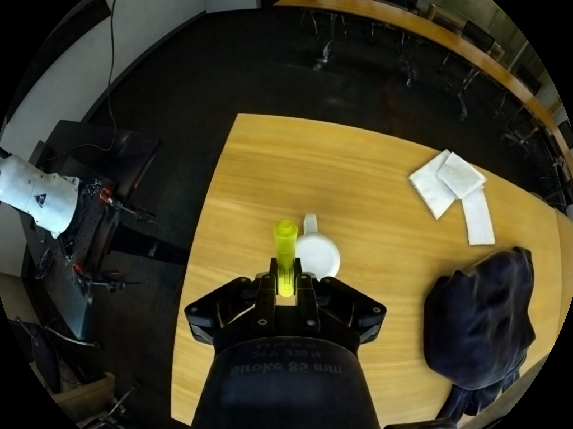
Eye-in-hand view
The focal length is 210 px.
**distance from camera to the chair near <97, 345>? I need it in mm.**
Approx. 825 mm.

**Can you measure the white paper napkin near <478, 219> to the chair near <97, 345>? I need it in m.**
Approx. 2.177 m.

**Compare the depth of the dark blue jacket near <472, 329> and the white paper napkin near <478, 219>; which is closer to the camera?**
The dark blue jacket.

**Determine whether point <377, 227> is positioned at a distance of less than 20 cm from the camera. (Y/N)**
N.

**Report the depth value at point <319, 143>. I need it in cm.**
Approx. 43.6 cm.

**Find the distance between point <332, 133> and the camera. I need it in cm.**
Approx. 44.5 cm.

